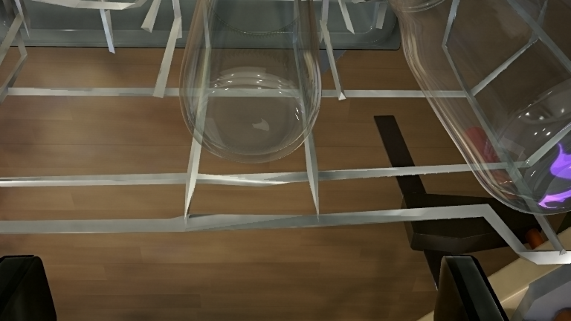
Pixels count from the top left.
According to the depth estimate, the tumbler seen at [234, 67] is 22.8 cm from the camera.
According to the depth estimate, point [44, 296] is 11.5 cm from the camera.
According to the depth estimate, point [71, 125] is 107.1 cm from the camera.
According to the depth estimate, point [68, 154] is 111.6 cm from the camera.
